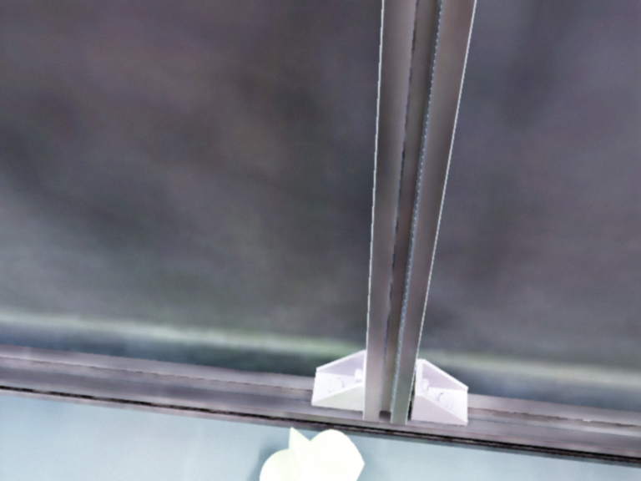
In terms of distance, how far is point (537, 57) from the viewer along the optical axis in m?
0.190

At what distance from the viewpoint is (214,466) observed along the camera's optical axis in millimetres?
335

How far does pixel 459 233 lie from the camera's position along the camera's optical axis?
0.827 feet

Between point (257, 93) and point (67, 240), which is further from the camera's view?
point (67, 240)

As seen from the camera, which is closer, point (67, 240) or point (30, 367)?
point (67, 240)

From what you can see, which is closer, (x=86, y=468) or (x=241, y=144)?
(x=241, y=144)

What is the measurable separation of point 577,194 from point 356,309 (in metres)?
0.108

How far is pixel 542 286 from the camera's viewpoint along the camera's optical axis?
270mm

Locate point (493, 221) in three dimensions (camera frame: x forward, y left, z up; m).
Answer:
(0.245, -0.060, 0.007)

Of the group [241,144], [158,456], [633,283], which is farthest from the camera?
[158,456]

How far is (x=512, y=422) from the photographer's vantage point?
0.331 meters

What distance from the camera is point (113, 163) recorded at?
24.6 cm

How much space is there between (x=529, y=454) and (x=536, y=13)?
0.225 metres

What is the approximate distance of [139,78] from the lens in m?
0.214

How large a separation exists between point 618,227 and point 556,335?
7.3cm

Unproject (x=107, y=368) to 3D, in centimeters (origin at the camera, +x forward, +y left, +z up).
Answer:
(34.9, 10.5, -6.3)

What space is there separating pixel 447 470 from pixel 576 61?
0.692ft

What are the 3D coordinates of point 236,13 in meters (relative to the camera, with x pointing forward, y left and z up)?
(0.191, 0.023, 0.061)

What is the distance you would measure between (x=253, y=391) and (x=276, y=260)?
3.67 inches

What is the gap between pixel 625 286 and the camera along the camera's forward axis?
264 mm

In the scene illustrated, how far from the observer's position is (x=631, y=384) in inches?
12.95

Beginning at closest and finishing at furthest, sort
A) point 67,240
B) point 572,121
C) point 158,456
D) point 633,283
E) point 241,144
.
point 572,121, point 241,144, point 633,283, point 67,240, point 158,456

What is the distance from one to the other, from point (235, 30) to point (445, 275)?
0.128 metres
